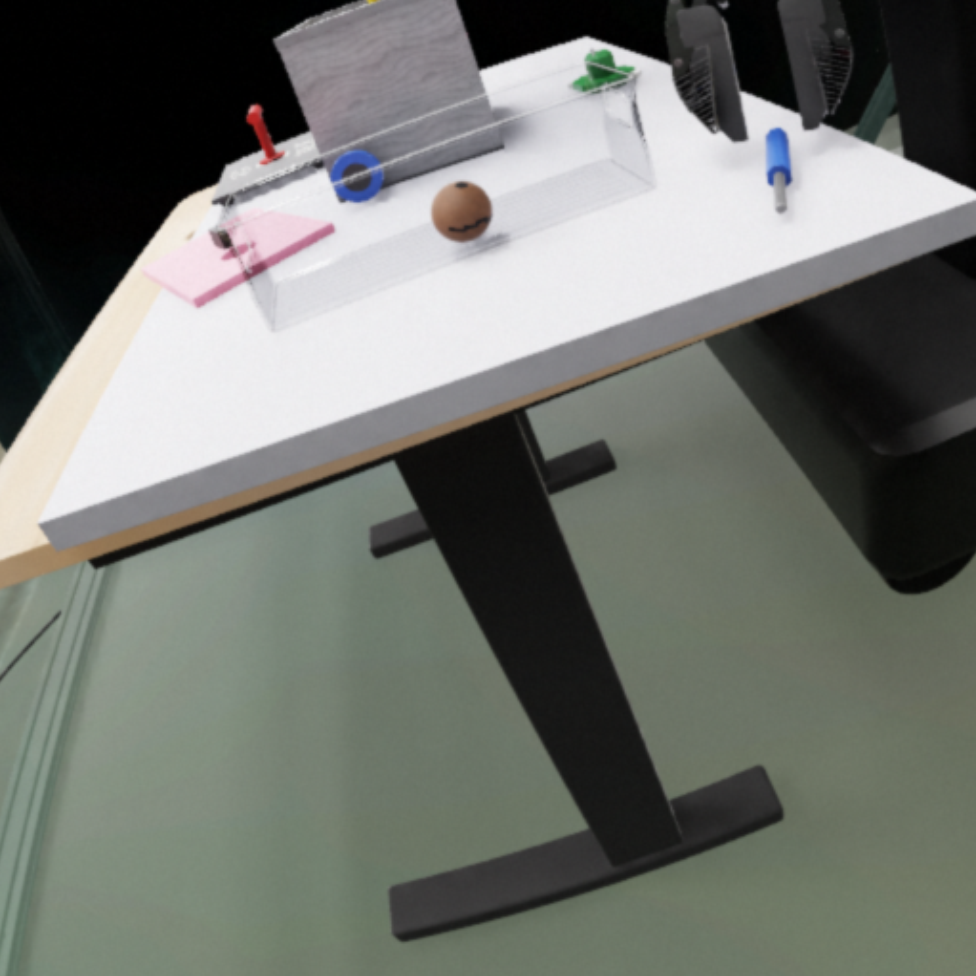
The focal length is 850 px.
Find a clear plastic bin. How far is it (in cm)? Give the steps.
Position in the image: (369, 247)
Edges: (240, 265), (639, 114)
Apparent span = sqrt((639 - 240)^2 + (265 - 114)^2) = 427 px
Physical span ≈ 24.3 cm
Distance = focal length * physical span / apparent span = 850 * 24.3 / 427 = 48.4 cm
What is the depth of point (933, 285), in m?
0.869
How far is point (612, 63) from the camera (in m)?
0.768
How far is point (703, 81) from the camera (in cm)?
48.3
